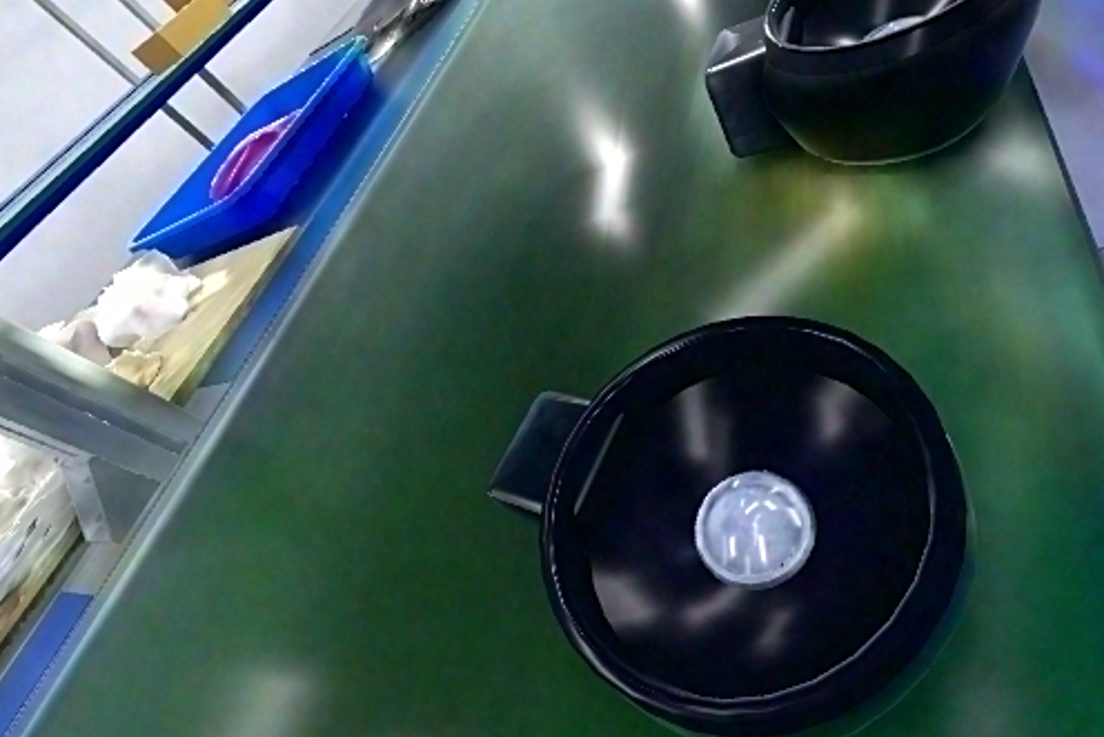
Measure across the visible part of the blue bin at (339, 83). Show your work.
Physical size ≈ 27.8 cm
Opposite edges: (173, 258), (364, 46)
Size in pixels = sqrt((364 - 173)^2 + (258 - 46)^2) = 285 px
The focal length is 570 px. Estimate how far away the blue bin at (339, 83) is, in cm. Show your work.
Distance = focal length * physical size / size in pixels = 570 * 27.8 / 285 = 55.6 cm
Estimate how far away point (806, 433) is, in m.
0.119
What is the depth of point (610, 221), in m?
0.252
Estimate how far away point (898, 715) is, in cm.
11.1
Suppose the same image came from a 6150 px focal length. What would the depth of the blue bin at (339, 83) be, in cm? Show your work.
Distance = focal length * physical size / size in pixels = 6150 * 27.8 / 285 = 599.9 cm
